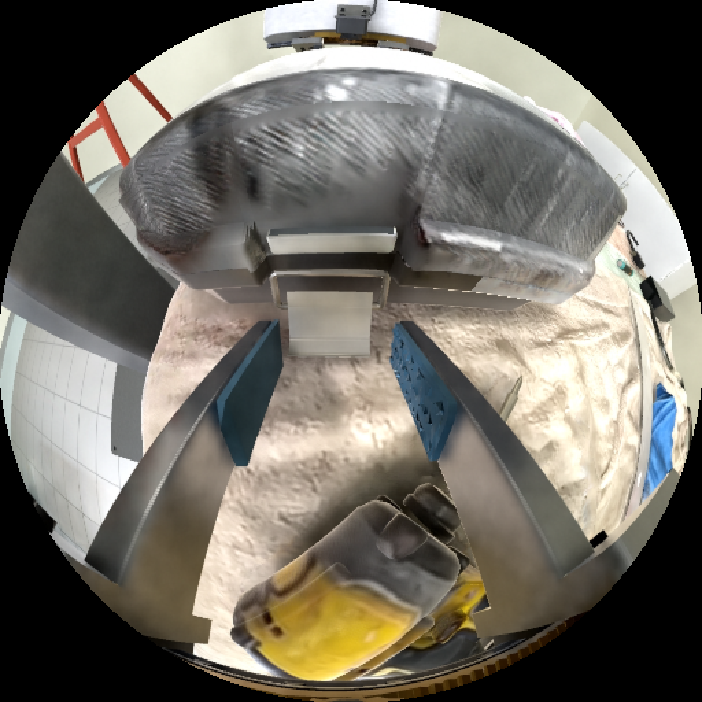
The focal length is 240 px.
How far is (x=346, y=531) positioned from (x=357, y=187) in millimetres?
103

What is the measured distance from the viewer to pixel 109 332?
19.1cm

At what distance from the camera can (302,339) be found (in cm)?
8.9

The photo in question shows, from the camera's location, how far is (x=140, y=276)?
0.242m

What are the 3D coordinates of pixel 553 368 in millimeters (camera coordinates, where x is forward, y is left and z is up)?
(111, -122, -10)

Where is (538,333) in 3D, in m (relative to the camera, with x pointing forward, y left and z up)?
(0.122, -0.118, 0.011)

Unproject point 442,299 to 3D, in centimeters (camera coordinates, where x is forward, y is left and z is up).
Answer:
(11.0, -4.4, 2.5)

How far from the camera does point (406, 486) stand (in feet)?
0.307

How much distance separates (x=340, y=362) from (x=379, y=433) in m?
0.035

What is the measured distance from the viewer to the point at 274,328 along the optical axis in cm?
8.3

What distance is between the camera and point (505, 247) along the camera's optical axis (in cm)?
6.1

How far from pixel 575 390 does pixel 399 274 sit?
137mm

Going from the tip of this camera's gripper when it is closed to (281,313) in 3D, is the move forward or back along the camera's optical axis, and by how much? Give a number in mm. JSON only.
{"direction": "forward", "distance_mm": 18}

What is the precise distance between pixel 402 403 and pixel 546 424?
8.8 centimetres

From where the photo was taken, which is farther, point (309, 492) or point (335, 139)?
point (309, 492)

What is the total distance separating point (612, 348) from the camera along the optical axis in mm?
126

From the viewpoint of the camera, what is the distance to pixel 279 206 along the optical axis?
0.181 feet

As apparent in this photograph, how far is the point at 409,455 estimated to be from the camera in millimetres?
99

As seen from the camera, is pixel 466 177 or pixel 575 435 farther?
pixel 575 435

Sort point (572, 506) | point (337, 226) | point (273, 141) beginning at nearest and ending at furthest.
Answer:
1. point (273, 141)
2. point (337, 226)
3. point (572, 506)

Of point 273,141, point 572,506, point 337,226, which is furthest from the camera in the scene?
point 572,506

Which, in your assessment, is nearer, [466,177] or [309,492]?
[466,177]

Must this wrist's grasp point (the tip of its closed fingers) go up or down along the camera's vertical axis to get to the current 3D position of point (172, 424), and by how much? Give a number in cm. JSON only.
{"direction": "down", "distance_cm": 1.6}

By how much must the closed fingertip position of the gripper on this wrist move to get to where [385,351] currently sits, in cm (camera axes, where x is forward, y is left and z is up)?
(1.6, -2.2, -0.3)

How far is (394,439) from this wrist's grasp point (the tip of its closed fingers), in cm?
4.8

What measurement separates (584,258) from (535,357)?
0.069 m

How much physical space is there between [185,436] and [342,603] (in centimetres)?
6.5
